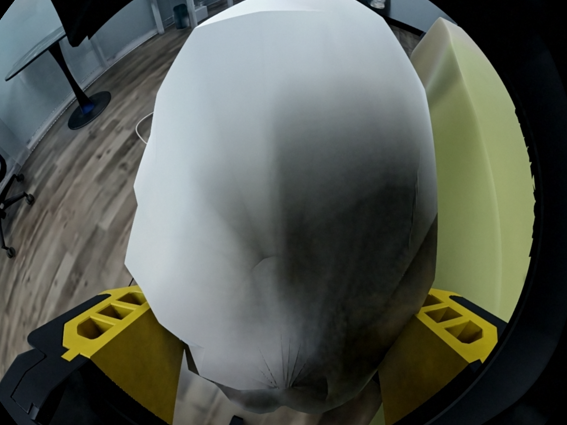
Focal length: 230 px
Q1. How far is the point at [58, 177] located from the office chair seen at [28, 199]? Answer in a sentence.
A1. Taking depth into account, the point at [58, 177] and the office chair seen at [28, 199] are 0.295 m apart.

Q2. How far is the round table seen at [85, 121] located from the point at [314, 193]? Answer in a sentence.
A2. Taking depth into account, the round table seen at [85, 121] and the point at [314, 193] are 2.004 m apart.

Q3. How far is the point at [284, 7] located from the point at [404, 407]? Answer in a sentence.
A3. Taking depth into account, the point at [284, 7] and the point at [404, 407] are 0.107 m apart.

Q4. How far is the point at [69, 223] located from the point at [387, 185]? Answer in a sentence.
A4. Taking depth into account, the point at [69, 223] and the point at [387, 185] are 1.464 m apart.

